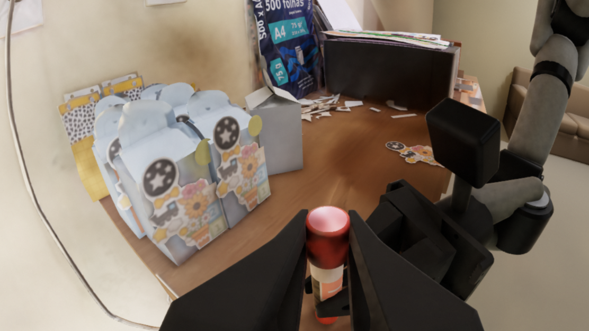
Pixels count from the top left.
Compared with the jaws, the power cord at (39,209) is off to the left.
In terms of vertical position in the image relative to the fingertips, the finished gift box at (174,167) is further up.
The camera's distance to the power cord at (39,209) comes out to 14.6 cm.
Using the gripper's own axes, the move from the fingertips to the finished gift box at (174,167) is 11.9 cm to the left, 1.2 cm down and 6.2 cm forward.
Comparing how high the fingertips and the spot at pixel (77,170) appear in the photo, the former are lower.
